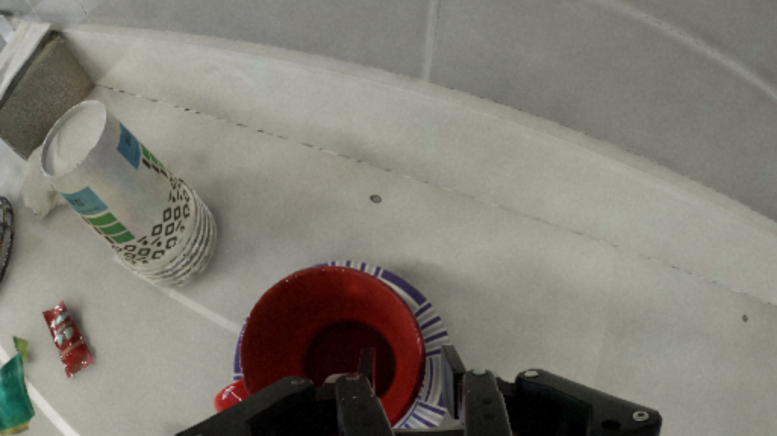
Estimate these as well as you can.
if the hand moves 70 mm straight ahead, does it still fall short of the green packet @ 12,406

nope

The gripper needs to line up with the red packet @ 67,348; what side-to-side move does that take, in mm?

306 mm left

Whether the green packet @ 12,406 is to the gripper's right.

nope

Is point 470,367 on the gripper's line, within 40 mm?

nope

